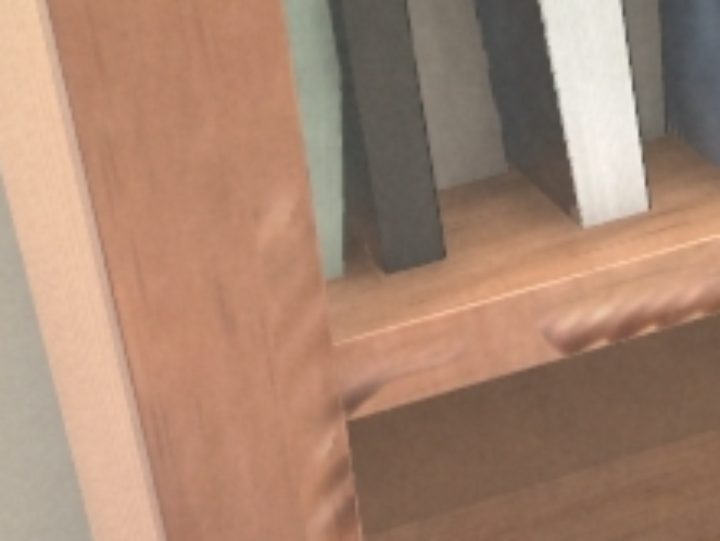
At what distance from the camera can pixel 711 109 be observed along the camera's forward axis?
16.33 inches

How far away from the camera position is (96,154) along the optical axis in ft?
0.860

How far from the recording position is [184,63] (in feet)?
0.854

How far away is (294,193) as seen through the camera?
278mm

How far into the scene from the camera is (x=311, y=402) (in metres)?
0.298

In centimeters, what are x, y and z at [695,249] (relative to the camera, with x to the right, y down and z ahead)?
(8.1, -0.5, 39.2)

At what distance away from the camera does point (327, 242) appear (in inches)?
15.31

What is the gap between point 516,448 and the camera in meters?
0.802

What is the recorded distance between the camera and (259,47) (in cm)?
26.3

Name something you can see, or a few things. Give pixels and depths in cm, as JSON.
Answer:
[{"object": "thin dark grey book", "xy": [379, 206], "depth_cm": 38.3}]

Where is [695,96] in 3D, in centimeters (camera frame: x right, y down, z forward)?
(8.7, -4.5, 42.1)

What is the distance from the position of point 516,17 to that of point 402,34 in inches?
1.46
